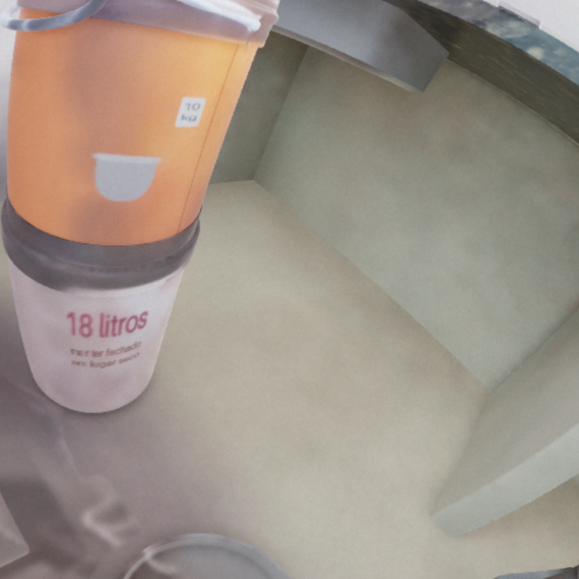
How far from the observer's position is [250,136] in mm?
1358

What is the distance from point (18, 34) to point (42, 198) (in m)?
0.174

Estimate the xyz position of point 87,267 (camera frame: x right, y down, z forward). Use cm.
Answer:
(-22.5, -2.5, 37.8)

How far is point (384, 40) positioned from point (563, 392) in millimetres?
763

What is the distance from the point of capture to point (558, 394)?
2.010 feet

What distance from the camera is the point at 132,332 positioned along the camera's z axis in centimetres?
49.0

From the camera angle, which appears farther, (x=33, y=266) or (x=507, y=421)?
(x=507, y=421)

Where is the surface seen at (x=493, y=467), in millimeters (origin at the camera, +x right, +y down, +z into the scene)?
(417, 359, 632)

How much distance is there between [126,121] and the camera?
28.4 centimetres

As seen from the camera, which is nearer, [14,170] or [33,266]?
[14,170]

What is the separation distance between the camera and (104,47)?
0.233 meters

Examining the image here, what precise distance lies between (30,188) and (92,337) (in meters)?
0.218

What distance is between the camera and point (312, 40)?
65.2 centimetres

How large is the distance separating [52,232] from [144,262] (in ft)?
0.376

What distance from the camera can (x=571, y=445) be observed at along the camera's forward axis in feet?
1.536

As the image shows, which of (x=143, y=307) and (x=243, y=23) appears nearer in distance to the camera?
(x=243, y=23)

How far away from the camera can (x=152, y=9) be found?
22.0 centimetres
